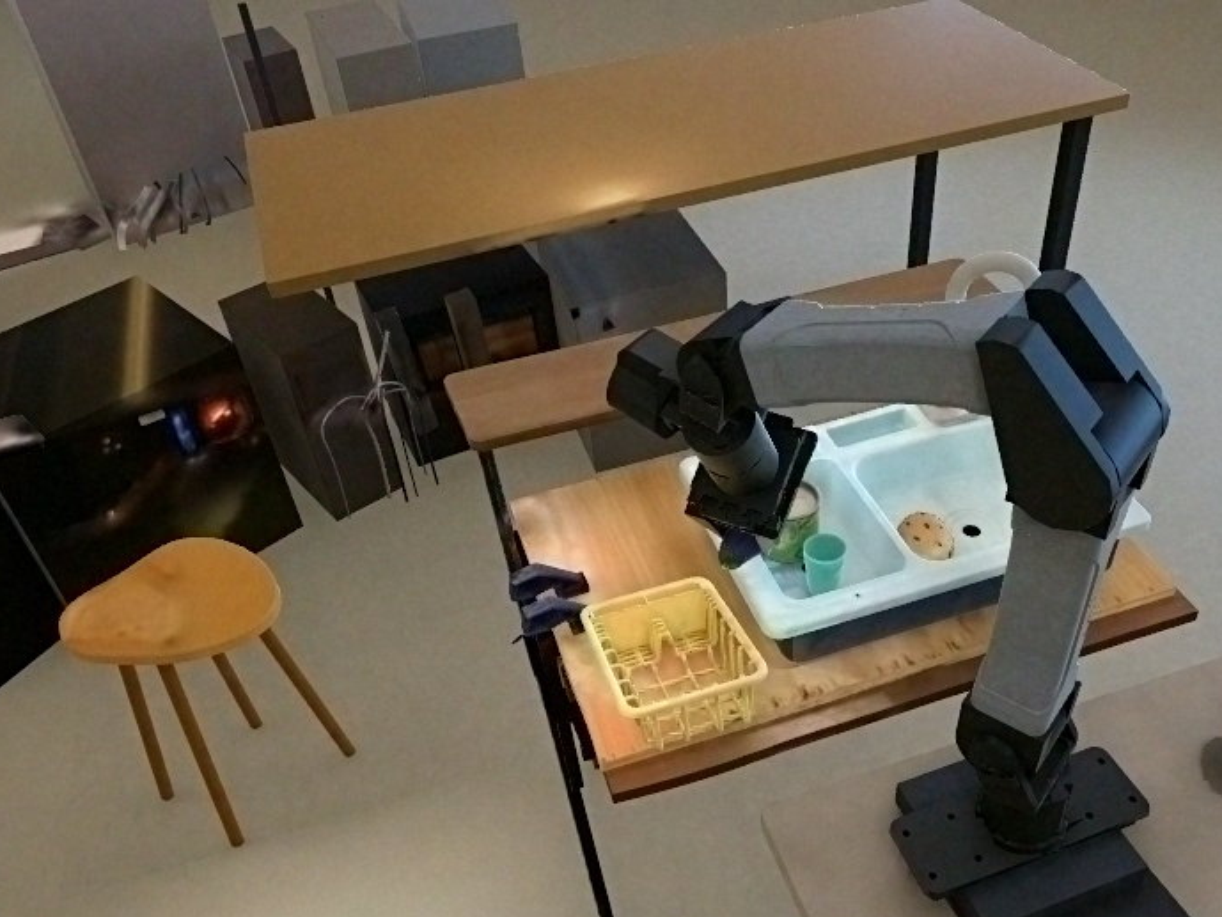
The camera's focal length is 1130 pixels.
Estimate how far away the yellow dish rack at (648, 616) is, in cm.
100.8
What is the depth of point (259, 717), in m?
2.014
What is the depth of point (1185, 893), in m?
0.885
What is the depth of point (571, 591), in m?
1.144
